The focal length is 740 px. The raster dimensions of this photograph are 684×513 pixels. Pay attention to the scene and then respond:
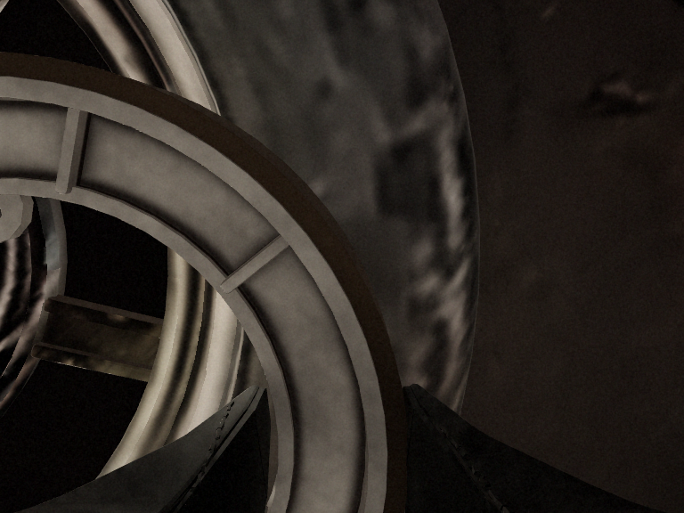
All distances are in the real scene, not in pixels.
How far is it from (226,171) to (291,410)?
4.3cm

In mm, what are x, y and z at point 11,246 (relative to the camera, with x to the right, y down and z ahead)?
(-110, -3, 246)

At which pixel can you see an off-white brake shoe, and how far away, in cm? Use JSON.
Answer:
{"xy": [313, 325], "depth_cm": 12.6}

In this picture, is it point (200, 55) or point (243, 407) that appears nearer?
point (243, 407)

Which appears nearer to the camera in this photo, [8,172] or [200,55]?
[8,172]

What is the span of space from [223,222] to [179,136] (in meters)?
0.018

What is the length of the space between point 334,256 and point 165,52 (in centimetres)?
10.9

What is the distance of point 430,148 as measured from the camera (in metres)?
0.190

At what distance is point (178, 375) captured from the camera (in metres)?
0.220

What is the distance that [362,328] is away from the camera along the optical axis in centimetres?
11.7

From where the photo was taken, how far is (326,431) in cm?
12.9

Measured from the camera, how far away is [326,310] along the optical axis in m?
0.126

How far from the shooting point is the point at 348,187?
0.615 ft

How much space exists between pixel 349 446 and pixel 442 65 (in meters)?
0.110

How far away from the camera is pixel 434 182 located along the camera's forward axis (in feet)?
0.626

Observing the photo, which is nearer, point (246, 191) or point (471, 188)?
point (246, 191)

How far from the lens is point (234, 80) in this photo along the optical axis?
0.186 m

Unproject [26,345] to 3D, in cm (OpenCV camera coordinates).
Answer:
(-9.6, 2.7, 22.4)
